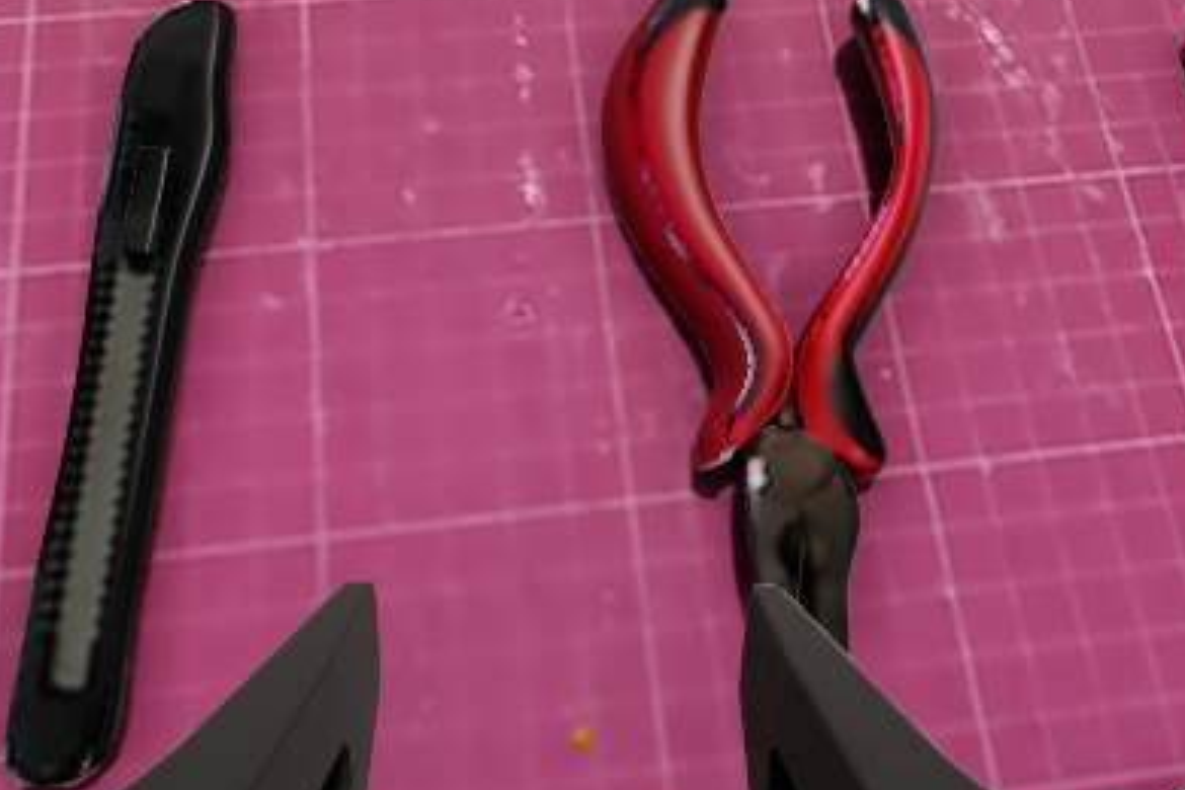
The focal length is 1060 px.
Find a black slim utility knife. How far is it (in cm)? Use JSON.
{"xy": [174, 202], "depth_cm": 18.0}
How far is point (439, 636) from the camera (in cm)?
16.5
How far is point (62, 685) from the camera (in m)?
0.154
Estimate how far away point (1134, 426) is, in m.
0.183
